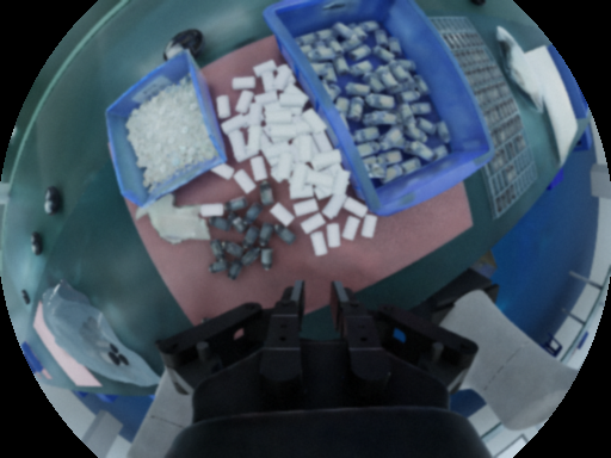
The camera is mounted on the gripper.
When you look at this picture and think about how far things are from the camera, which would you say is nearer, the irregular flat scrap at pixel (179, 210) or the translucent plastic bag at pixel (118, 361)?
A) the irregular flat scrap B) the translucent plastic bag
A) the irregular flat scrap
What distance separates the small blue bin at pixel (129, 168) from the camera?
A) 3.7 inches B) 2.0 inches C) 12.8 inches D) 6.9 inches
D) 6.9 inches
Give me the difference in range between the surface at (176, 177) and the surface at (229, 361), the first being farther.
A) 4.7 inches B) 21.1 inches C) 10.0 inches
A) 4.7 inches
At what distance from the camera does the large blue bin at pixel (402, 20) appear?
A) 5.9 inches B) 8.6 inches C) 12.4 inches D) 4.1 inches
A) 5.9 inches
